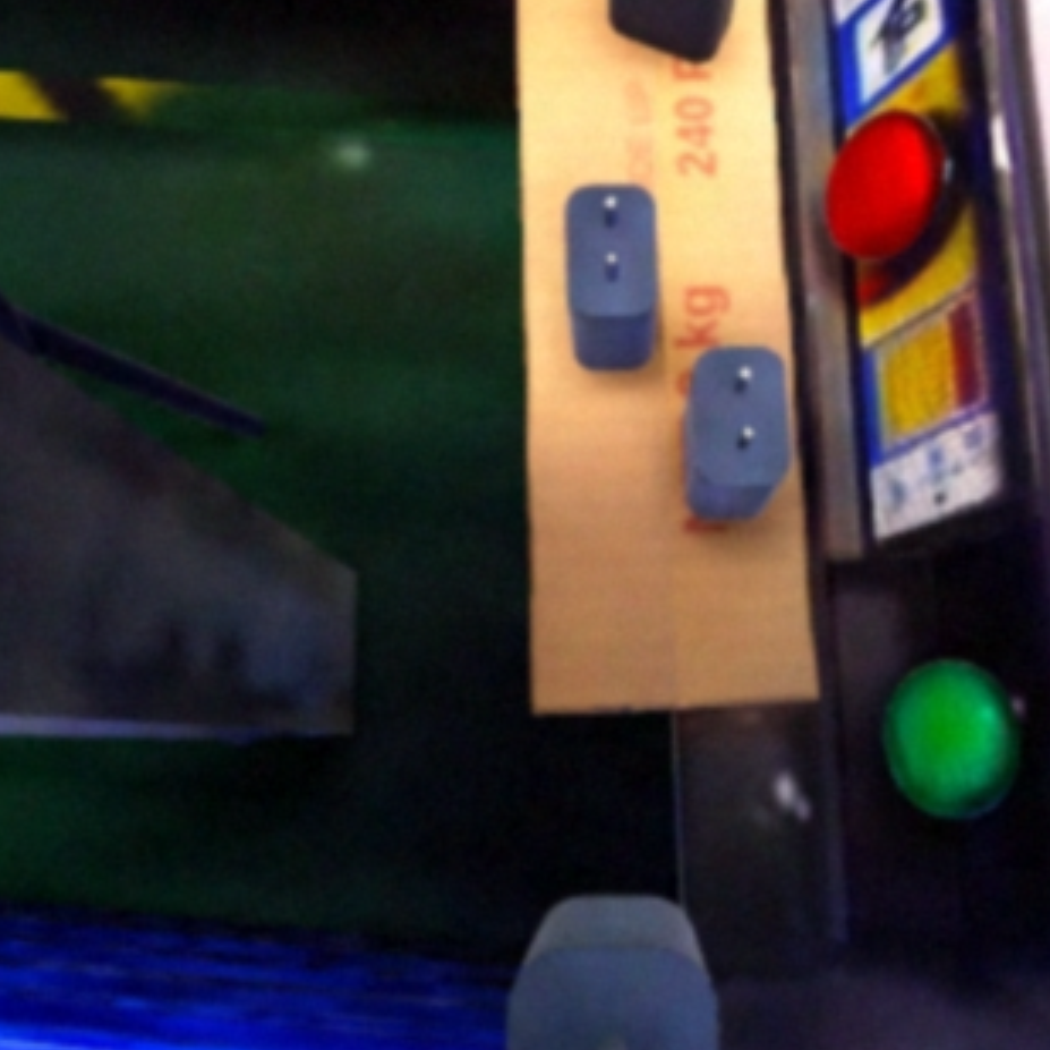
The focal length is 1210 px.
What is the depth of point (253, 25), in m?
1.177
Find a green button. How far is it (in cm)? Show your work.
Location: (949, 705)
Edges: (951, 662), (951, 818)
Span in pixels = 818 − 662 = 156 px
Real span ≈ 3.8 cm
Depth = focal length × real span / span in pixels = 1210 × 3.8 / 156 = 29.5 cm
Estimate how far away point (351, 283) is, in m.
1.126
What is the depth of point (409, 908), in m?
1.019
